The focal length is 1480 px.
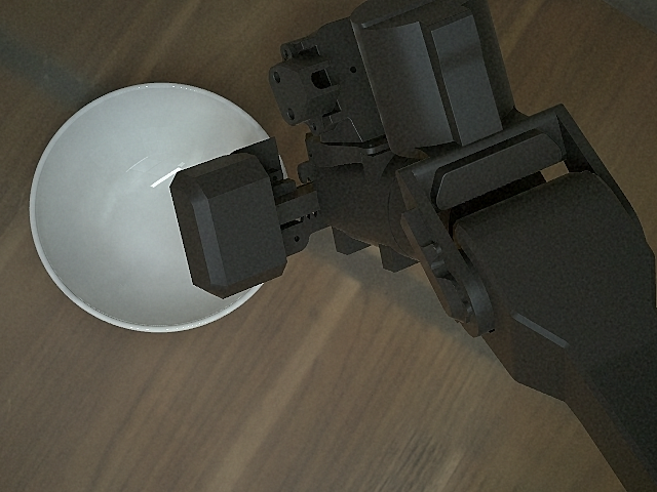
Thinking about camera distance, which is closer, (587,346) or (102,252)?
(587,346)

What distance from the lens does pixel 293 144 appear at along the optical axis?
87.4 centimetres

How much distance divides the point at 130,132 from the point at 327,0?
0.154 metres

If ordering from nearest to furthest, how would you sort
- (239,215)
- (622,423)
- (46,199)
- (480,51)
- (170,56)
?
(622,423), (480,51), (239,215), (46,199), (170,56)

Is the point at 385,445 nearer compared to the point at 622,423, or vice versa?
the point at 622,423

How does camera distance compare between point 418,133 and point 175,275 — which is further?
point 175,275

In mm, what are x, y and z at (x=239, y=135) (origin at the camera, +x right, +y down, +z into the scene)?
(-49, -62, 824)

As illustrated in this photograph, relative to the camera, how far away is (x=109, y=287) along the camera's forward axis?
82.3 cm

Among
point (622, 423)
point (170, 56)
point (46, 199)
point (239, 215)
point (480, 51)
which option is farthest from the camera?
point (170, 56)

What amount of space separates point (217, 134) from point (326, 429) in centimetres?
17.8

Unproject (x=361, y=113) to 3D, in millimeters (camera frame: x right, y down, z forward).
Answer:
(15, -61, 682)

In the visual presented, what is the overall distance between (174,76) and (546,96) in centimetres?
22.4

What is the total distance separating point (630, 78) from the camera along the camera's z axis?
89.9 centimetres

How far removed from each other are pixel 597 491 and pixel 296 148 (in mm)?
264

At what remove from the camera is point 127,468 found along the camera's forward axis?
2.688 ft

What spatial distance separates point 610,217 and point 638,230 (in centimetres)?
1.1

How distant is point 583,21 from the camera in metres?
0.907

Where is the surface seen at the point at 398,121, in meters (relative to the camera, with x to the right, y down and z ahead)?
(0.029, -0.052, 0.616)

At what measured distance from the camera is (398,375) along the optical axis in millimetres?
843

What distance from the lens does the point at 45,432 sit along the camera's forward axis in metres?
0.822

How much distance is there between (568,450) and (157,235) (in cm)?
26.4

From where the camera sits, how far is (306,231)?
724 mm

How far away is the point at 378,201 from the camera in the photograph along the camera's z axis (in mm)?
670
